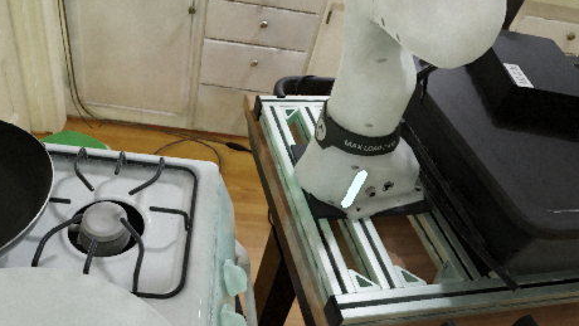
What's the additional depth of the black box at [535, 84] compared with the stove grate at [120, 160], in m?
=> about 0.136 meters
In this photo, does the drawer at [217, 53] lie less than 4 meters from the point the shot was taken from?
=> yes
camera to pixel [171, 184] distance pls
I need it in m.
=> about 0.717 meters
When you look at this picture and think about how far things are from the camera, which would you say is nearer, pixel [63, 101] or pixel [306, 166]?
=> pixel [306, 166]
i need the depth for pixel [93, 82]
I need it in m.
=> about 1.973 meters
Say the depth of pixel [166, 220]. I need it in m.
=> about 0.664 meters
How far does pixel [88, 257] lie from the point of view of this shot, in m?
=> about 0.533 meters
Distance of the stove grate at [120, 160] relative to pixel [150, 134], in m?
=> about 1.529 meters
